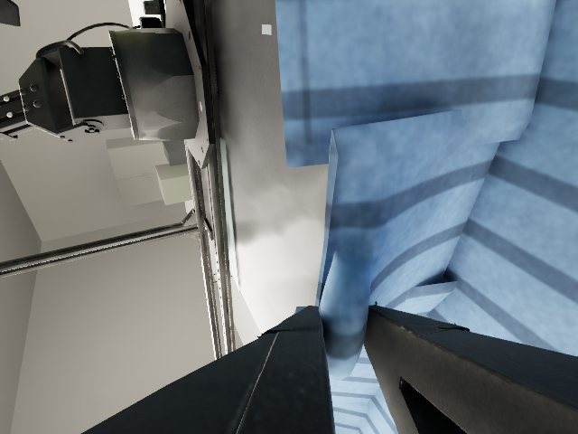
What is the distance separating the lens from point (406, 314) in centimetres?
7.8

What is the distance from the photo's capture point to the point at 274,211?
12.96 inches

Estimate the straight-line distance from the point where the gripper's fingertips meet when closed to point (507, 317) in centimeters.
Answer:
7.1

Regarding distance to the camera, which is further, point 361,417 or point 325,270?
point 361,417

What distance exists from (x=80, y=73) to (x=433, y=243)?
41.4 centimetres

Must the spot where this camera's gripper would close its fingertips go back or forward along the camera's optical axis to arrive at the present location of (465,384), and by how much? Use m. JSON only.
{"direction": "back", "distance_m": 0.050}

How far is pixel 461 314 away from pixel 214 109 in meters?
0.375

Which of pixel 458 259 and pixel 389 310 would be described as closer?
pixel 389 310

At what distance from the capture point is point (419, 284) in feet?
0.438

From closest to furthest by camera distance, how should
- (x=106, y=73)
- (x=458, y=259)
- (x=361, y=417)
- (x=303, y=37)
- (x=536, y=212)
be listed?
1. (x=303, y=37)
2. (x=536, y=212)
3. (x=458, y=259)
4. (x=361, y=417)
5. (x=106, y=73)

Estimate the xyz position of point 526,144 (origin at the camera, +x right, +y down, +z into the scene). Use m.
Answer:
(0.075, -0.023, 0.101)

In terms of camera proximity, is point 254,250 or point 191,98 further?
point 254,250

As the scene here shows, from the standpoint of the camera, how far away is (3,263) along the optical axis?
1.871 feet

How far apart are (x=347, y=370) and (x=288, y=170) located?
0.207 m

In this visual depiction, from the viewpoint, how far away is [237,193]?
17.15 inches

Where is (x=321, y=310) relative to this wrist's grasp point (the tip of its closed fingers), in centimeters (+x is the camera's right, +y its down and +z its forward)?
(-0.7, -0.5, -1.2)

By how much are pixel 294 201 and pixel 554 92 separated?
199 millimetres

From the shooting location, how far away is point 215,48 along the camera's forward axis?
14.74 inches

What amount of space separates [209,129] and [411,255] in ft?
1.011

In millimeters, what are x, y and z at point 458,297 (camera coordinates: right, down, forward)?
(73, 35, 138)

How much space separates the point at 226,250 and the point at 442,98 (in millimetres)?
503

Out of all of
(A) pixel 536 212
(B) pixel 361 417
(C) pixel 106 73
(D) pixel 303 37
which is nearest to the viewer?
(D) pixel 303 37

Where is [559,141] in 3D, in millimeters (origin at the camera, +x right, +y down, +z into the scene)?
(78, -22, 93)

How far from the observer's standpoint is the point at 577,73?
0.086 metres

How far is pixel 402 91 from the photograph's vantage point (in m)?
0.085

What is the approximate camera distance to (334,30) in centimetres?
7.6

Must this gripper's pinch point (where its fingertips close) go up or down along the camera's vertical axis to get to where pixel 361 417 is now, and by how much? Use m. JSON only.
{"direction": "down", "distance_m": 0.120}
